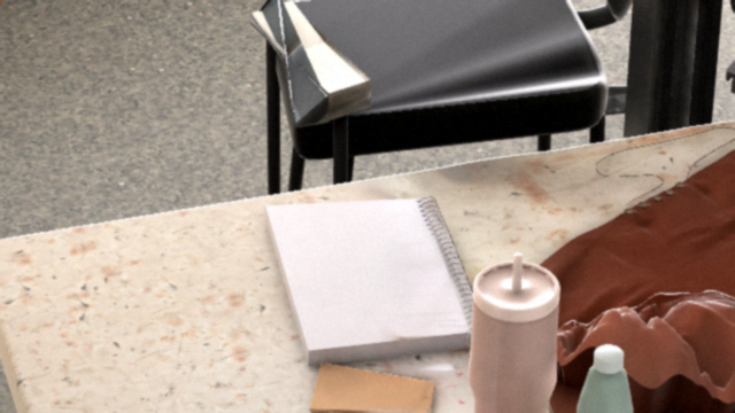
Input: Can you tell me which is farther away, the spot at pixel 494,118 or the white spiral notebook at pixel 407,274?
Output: spot at pixel 494,118
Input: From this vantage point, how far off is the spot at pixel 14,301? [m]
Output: 3.3
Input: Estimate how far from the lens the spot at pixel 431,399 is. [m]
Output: 3.2
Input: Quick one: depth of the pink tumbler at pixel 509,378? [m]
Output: 3.0
